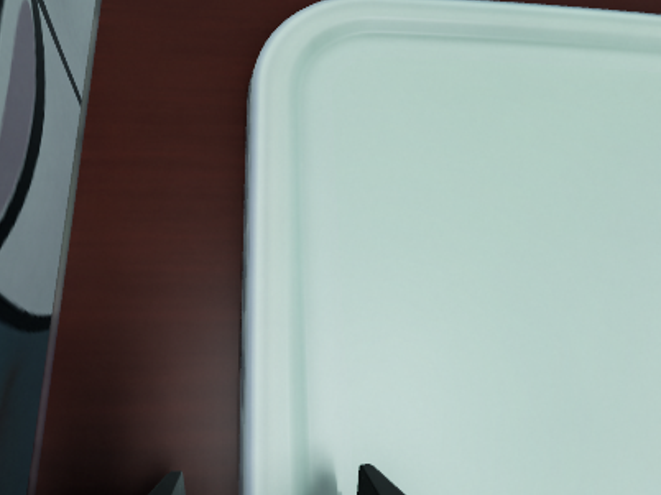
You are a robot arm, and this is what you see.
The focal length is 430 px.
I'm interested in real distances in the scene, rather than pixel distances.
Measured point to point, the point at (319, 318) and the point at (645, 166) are 14 cm apart.
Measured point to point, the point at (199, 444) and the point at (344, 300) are 6 cm apart.
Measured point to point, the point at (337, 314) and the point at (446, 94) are 10 cm apart.
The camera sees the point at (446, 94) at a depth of 18 cm.
